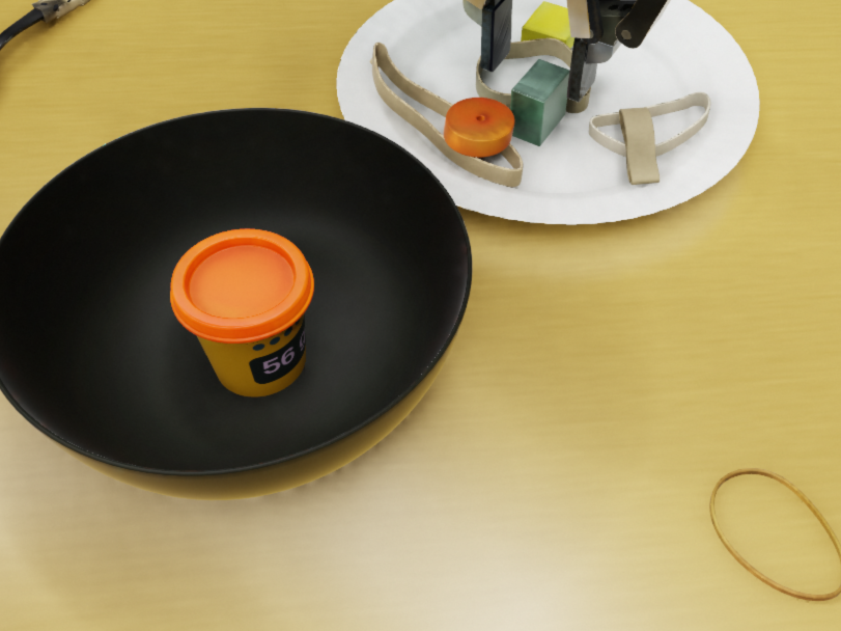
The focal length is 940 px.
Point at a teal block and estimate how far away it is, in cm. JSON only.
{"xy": [537, 120], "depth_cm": 48.1}
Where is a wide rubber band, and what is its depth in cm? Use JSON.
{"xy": [632, 130], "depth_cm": 48.4}
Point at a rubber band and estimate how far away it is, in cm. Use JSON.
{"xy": [772, 582], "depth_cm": 34.1}
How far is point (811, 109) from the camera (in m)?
0.53
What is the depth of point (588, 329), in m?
0.42
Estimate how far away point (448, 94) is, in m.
0.52
